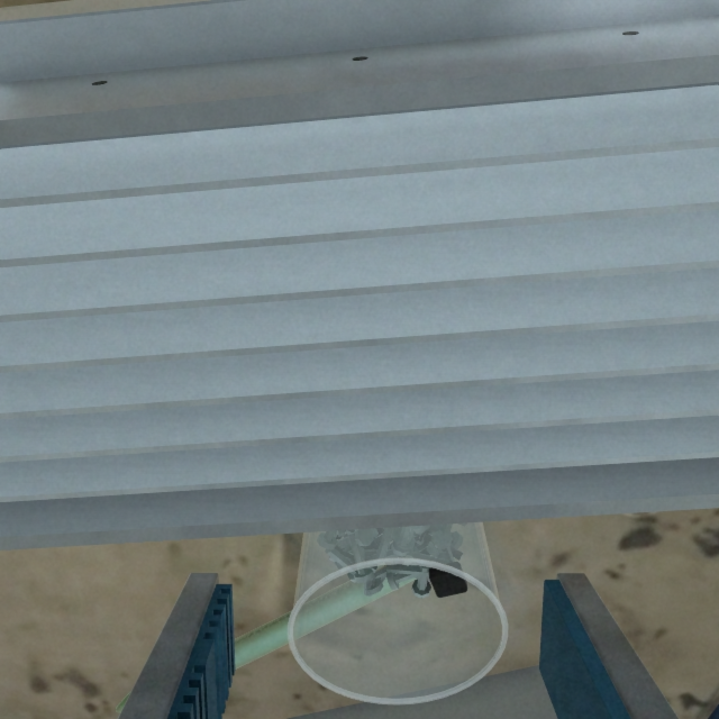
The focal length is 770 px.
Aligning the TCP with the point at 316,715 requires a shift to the left.
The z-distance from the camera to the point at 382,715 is 25.3 centimeters.
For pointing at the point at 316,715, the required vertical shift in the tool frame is down.
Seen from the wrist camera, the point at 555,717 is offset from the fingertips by 5.3 centimeters right.
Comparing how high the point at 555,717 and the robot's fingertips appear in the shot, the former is lower.
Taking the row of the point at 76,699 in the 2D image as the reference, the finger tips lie above it.
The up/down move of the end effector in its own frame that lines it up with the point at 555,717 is 6.6 centimeters down.
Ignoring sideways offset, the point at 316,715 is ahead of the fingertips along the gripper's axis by 8.4 centimeters.
